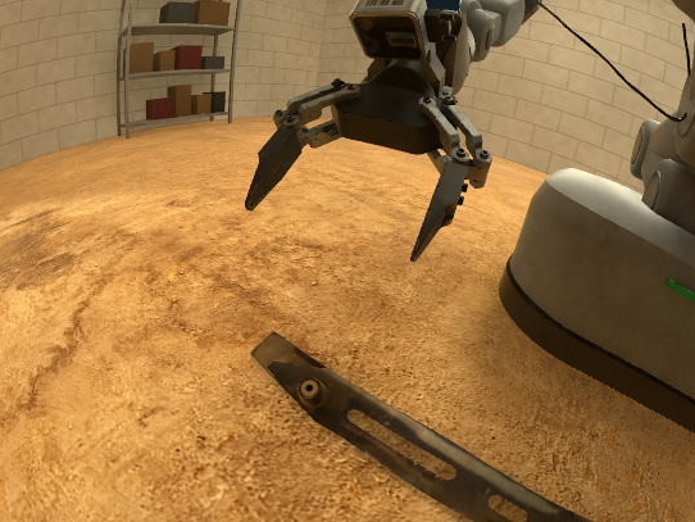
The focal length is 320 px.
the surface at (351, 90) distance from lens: 19.2 centimetres
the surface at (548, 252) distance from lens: 35.5 centimetres
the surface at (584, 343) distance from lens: 31.6 centimetres
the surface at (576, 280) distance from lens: 31.6 centimetres
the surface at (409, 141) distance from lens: 18.9 centimetres
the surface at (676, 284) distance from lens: 21.9 centimetres
